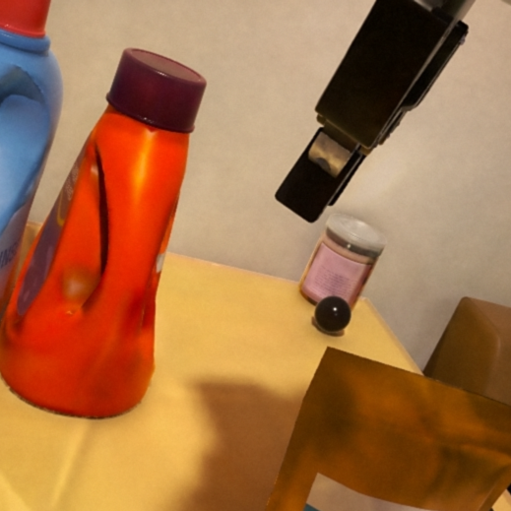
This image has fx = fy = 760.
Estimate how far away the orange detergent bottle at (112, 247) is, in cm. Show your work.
Physical size ≈ 24.5 cm
Opposite edges: (53, 411), (157, 128)
Size in the image = √((157 − 53)² + (411 − 128)²) = 302 px
Depth = focal length × physical size / size in the image = 760 × 24.5 / 302 = 61.7 cm
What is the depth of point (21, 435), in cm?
58.8
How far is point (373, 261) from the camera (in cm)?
102.1
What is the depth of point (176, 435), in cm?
66.7
